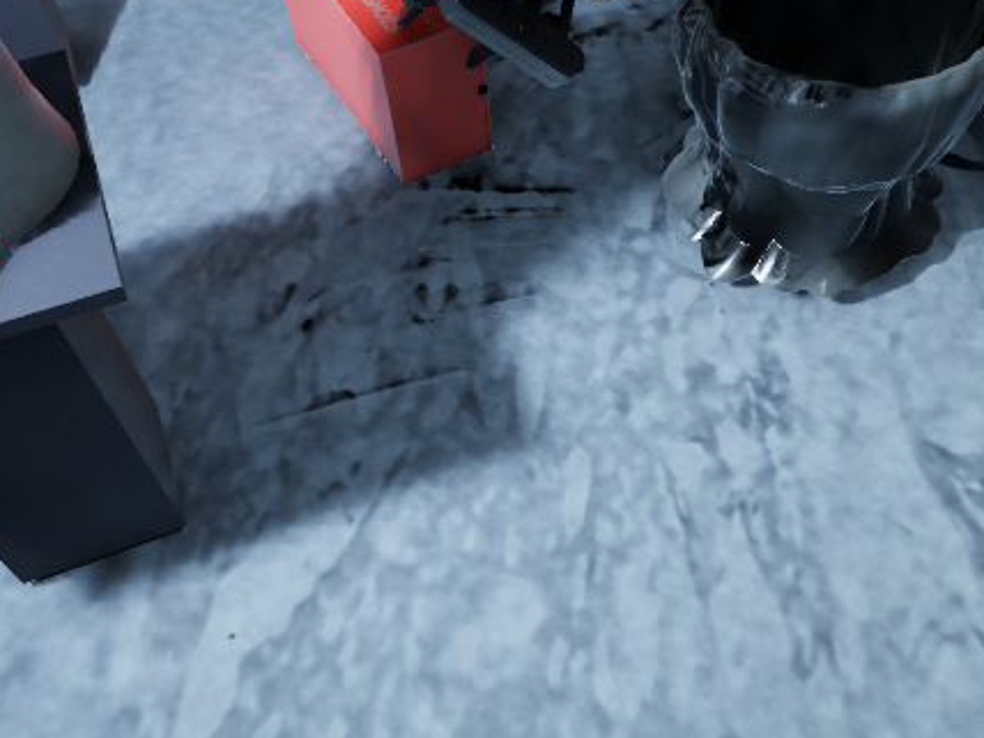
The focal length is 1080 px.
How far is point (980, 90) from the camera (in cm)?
86.0
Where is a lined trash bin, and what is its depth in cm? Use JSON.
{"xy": [787, 26], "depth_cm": 104.7}
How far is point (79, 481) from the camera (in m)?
0.786
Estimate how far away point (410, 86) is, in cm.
103.4
